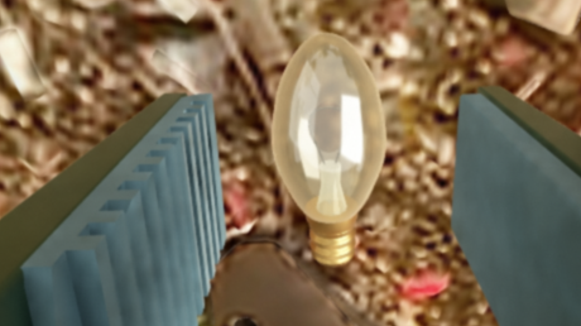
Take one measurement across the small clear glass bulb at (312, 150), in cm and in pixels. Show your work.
Actual span: about 2.0 cm
Opposite edges: (273, 150), (386, 150)
Span in the image = 386 - 273 = 113 px
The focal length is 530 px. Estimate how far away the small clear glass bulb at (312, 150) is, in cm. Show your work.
Distance = focal length * actual span / span in the image = 530 * 2.0 / 113 = 9.4 cm
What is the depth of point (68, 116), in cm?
10.4
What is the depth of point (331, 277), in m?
0.119
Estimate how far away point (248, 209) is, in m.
0.112
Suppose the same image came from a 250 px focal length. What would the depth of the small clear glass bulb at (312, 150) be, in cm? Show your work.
Distance = focal length * actual span / span in the image = 250 * 2.0 / 113 = 4.4 cm
